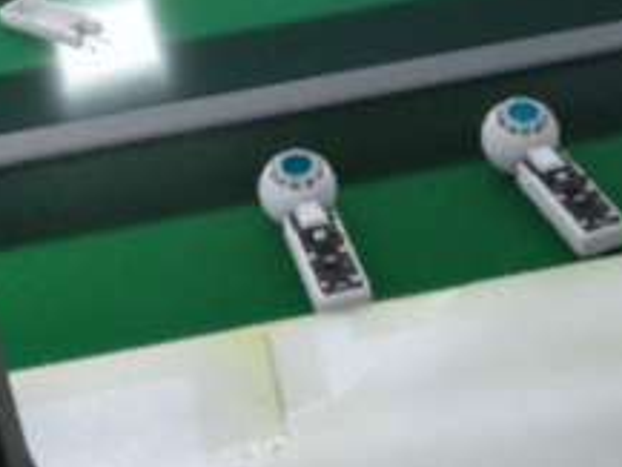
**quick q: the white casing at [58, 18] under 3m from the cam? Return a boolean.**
true

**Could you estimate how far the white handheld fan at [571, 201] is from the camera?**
about 1.42m

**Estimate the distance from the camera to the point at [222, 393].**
about 1.29m

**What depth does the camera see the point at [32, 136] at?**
about 1.62m

